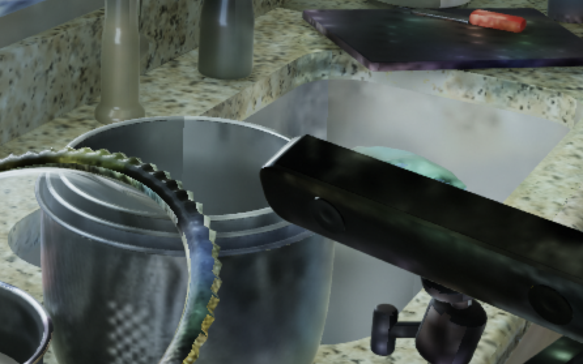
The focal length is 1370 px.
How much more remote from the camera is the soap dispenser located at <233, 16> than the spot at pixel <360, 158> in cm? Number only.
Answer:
108
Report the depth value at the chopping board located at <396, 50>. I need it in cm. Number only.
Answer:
186
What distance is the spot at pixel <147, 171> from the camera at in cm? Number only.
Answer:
93
